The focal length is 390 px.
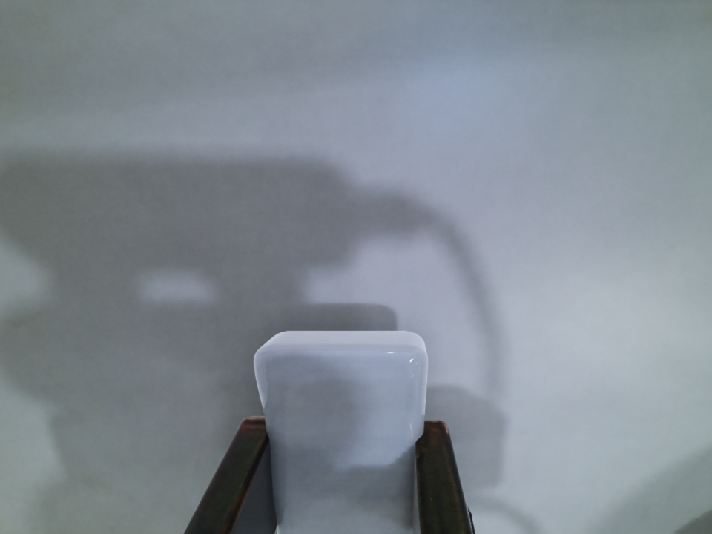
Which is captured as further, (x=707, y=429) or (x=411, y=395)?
(x=707, y=429)

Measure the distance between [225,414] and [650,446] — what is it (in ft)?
0.439

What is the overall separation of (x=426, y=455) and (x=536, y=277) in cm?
5.8

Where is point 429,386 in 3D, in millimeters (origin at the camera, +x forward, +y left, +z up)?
(115, -22, -36)

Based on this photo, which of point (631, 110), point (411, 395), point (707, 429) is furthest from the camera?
point (707, 429)

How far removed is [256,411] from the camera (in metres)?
0.121

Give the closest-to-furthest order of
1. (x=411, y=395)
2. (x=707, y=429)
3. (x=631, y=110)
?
(x=411, y=395)
(x=631, y=110)
(x=707, y=429)

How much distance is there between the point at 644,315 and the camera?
104 millimetres

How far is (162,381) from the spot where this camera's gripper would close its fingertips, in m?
0.065

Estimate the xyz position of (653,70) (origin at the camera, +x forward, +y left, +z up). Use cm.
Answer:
(8.7, -7.1, 4.7)

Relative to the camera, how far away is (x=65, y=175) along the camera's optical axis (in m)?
0.104

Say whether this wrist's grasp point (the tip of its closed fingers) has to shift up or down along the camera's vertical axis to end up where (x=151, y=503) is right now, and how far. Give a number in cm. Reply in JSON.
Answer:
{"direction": "down", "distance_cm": 3.6}

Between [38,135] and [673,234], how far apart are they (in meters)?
0.164

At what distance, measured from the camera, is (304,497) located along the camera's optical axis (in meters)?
0.078

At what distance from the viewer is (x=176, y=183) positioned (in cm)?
10.2

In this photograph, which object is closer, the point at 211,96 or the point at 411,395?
the point at 411,395

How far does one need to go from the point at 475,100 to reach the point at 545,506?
13.0cm

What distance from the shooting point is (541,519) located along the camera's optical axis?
126 mm

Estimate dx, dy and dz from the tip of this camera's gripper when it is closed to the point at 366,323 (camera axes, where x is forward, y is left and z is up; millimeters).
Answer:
(23, -4, 26)

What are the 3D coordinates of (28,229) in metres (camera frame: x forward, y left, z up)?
(0.109, 0.085, 0.010)

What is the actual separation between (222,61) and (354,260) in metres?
0.057

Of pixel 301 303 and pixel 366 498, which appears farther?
pixel 301 303

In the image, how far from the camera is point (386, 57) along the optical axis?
9.0cm

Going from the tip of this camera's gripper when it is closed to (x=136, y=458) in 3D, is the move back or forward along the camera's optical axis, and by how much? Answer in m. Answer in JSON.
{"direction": "forward", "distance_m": 0.042}

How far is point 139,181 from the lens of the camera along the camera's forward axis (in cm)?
10.3

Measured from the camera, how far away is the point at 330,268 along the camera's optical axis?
10.6cm

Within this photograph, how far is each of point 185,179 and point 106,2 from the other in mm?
41
